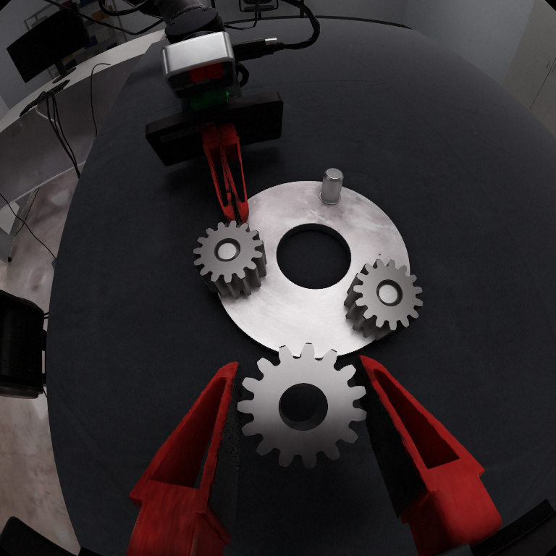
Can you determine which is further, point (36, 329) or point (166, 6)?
point (36, 329)

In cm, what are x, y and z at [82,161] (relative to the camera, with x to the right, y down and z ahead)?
(-104.9, -62.9, 106.1)

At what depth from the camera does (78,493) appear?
0.11 metres

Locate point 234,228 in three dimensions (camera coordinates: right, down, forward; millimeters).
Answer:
(-26, -30, 155)

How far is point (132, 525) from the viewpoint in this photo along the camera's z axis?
10.6 cm

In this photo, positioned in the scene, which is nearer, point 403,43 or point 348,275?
point 348,275

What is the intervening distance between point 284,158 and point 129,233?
154 millimetres

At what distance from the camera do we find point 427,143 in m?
0.24

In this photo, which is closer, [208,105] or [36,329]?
[208,105]

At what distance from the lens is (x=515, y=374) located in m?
0.14

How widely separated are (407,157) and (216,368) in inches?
10.15

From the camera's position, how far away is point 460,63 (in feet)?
1.36

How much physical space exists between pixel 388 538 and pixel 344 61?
0.60 metres

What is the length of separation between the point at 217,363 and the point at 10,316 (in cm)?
47.6

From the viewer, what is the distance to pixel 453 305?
0.17 m

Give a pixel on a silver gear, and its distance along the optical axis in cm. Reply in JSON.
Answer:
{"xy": [362, 307], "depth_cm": 13.6}

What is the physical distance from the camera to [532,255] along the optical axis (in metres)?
0.18

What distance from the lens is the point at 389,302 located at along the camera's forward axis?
0.13 m
